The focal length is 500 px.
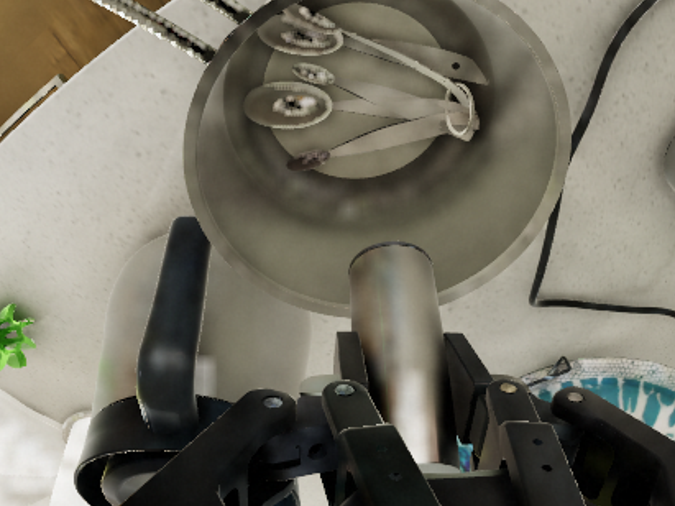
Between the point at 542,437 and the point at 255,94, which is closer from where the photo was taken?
the point at 542,437

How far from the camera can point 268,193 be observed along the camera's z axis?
30.5 cm

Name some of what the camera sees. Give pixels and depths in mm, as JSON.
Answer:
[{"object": "spoons", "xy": [434, 119], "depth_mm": 299}, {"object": "power cord", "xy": [633, 17], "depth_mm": 252}, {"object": "steel pot", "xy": [398, 201], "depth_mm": 329}]

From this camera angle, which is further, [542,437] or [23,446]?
[23,446]

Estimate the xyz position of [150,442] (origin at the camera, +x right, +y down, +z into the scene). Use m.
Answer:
(-0.087, 0.088, 0.211)

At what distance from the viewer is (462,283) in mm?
257

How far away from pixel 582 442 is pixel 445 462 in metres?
0.041

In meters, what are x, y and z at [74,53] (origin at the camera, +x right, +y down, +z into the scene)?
(-0.643, -0.514, 1.065)

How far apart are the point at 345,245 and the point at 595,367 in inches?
12.38

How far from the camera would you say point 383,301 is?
0.163 metres

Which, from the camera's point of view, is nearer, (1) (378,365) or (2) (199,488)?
(2) (199,488)

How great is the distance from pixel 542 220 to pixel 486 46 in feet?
0.339

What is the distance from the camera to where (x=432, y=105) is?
0.295m

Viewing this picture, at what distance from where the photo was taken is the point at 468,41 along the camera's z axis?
26.8 centimetres

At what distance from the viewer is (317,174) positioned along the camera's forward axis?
322mm

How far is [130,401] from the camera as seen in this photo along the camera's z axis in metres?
0.234

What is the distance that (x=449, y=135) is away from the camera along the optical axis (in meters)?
0.311

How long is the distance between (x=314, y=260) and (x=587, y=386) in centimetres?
34.5
